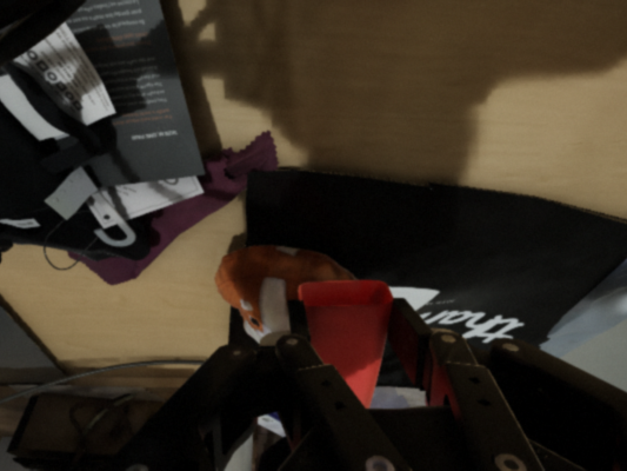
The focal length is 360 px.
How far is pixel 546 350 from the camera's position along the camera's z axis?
403mm

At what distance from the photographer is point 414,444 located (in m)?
0.084

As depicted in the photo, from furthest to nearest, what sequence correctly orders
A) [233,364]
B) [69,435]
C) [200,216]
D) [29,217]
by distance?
[69,435], [200,216], [29,217], [233,364]

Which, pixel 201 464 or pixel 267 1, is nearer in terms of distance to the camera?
pixel 201 464

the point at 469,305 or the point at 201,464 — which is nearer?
the point at 201,464

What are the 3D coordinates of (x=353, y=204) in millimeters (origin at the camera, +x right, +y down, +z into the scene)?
(26, -21, 238)

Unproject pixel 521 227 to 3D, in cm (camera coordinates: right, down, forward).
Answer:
(15.3, -0.6, 27.3)

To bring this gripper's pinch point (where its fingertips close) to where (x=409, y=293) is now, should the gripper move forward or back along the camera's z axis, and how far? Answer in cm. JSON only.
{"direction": "forward", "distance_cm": 11.7}

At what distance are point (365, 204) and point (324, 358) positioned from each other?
4.21 inches

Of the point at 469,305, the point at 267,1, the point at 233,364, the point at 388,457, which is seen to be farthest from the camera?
the point at 469,305

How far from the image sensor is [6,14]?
6.8 cm

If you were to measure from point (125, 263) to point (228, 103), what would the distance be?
0.168 m

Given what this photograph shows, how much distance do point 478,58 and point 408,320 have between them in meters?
0.141

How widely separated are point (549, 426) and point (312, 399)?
0.272ft

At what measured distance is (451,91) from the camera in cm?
20.1

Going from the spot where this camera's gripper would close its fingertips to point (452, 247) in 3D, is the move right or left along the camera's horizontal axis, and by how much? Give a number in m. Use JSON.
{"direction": "right", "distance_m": 0.087}

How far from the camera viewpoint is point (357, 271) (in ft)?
0.845

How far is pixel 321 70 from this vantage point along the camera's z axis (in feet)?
0.610

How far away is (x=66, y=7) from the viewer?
76 mm

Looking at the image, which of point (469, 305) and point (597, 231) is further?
point (469, 305)

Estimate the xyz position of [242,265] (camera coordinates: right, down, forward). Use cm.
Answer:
(-4.6, 1.9, 22.5)

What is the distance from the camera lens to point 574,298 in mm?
341

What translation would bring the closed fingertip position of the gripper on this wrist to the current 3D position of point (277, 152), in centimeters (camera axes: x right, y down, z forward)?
(-3.8, -9.1, 4.8)

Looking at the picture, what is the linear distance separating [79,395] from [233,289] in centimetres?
37.5

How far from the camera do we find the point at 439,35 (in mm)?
180

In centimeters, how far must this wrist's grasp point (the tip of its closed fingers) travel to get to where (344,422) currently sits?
9.2

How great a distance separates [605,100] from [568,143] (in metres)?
0.028
